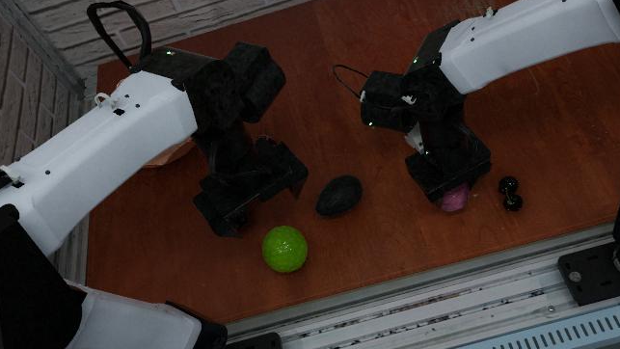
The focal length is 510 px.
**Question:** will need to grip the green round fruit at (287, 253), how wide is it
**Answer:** Approx. 6.9 centimeters.

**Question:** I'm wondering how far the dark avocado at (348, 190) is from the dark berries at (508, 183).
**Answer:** Approx. 24.7 centimeters.

